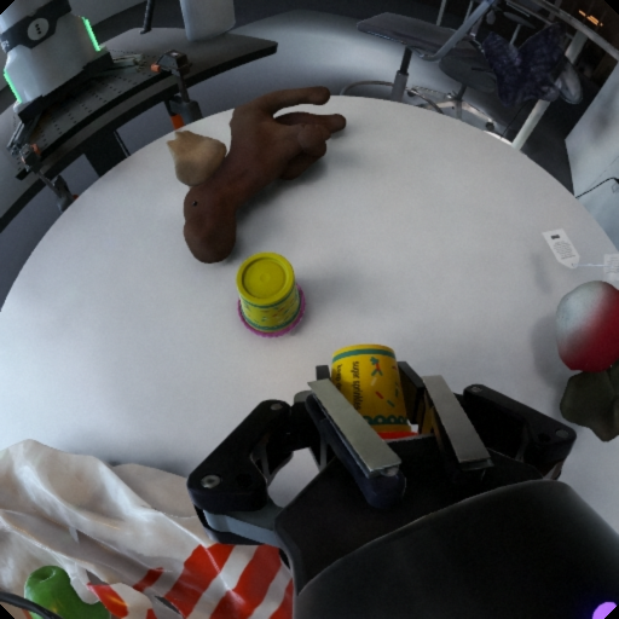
[INFO] lens-to-tall seat at x=432, y=36 distance: 73.3 centimeters.
[INFO] the plush radish at x=580, y=399 distance from lens: 18.2 centimeters.
[INFO] farther item, the brown toy at x=261, y=151 vs the point at x=65, y=502: The brown toy at x=261, y=151.
[INFO] the brown toy at x=261, y=151 → the plush radish at x=580, y=399 length: 37.2 centimeters.
[INFO] depth of the point at x=528, y=238: 27.6 centimeters.
[INFO] the point at x=543, y=389 depth (from camera): 21.5 centimeters.
[INFO] measured depth of the point at x=62, y=414: 19.1 centimeters.
